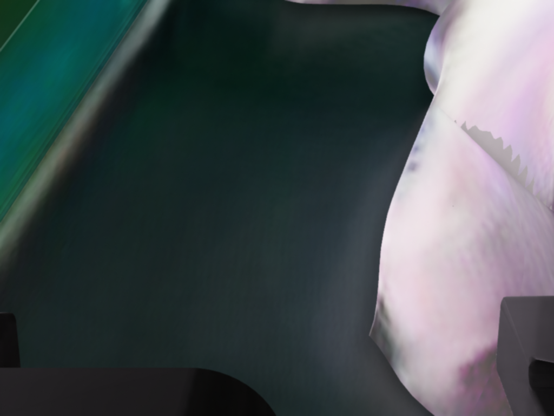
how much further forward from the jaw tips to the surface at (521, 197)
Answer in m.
0.109 m
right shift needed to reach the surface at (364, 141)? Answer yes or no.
yes
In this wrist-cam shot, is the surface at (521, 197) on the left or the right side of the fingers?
right
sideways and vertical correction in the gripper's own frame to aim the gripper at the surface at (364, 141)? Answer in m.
right 0.042 m and up 0.015 m
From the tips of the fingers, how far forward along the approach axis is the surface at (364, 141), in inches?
6.7 in
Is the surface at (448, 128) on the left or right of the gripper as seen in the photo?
right
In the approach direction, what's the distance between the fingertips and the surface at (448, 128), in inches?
4.1 in
